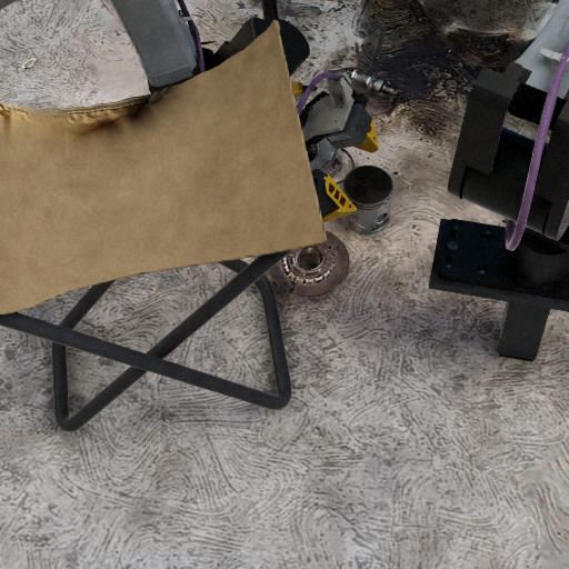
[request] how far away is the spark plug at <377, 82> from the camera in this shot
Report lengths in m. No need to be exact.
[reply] 1.7
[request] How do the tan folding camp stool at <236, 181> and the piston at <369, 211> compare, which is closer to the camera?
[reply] tan folding camp stool
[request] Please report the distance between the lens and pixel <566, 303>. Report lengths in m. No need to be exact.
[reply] 1.3
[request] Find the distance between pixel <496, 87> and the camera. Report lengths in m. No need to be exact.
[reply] 0.9
